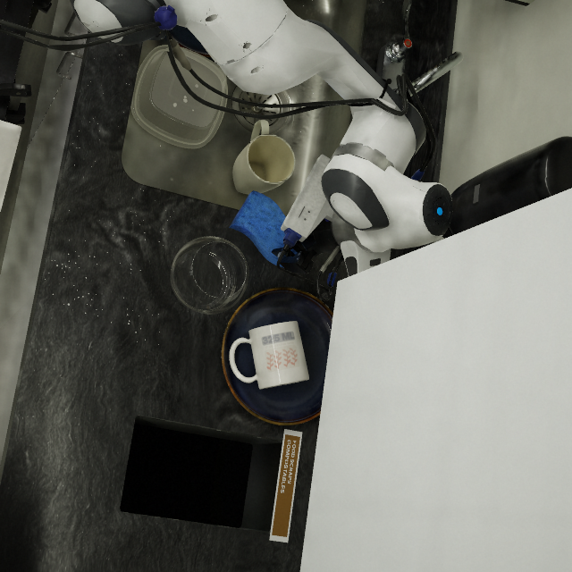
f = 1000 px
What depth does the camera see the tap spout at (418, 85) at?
The distance between the lens and the tap spout at (418, 85) is 1.52 m.
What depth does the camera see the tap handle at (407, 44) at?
The distance between the lens and the tap handle at (407, 44) is 1.78 m.
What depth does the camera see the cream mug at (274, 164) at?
The distance between the lens and the cream mug at (274, 164) is 1.83 m.
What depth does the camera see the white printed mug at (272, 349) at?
The distance between the lens and the white printed mug at (272, 349) is 1.56 m.
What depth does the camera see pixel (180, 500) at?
The distance between the lens and pixel (180, 500) is 2.30 m.
